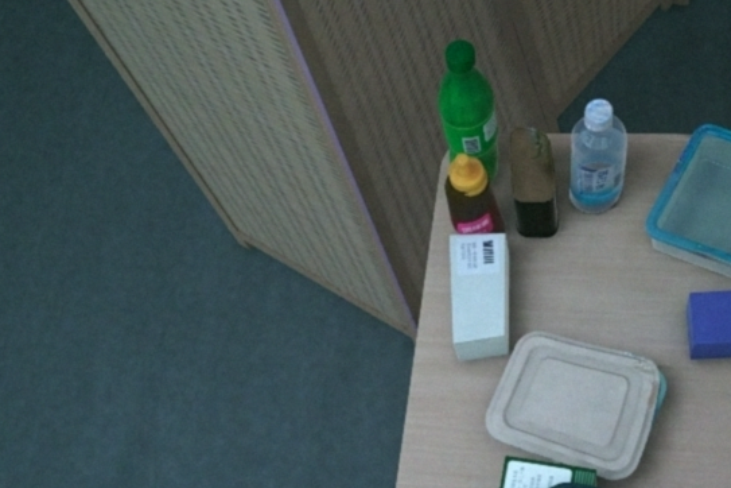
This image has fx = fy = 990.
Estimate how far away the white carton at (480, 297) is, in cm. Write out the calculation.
True size ≈ 13.8 cm
Edges: (478, 234), (482, 356)
Size in pixels = √((482 − 478)² + (356 − 234)²) = 122 px
Depth = focal length × true size / size in pixels = 990 × 13.8 / 122 = 112.0 cm
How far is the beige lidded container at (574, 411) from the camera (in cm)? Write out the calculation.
True size ≈ 16.5 cm
Edges: (502, 374), (650, 426)
Size in pixels = √((650 − 502)² + (426 − 374)²) = 157 px
Depth = focal length × true size / size in pixels = 990 × 16.5 / 157 = 104.0 cm
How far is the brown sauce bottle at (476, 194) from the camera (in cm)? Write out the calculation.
True size ≈ 5.1 cm
Edges: (448, 205), (492, 189)
Size in pixels = √((492 − 448)² + (205 − 189)²) = 47 px
Depth = focal length × true size / size in pixels = 990 × 5.1 / 47 = 107.4 cm
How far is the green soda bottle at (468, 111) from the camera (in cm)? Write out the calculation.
True size ≈ 5.7 cm
Edges: (441, 115), (493, 109)
Size in pixels = √((493 − 441)² + (115 − 109)²) = 52 px
Depth = focal length × true size / size in pixels = 990 × 5.7 / 52 = 108.5 cm
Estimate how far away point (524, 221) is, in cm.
113.8
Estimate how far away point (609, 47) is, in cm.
202.9
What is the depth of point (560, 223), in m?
1.17
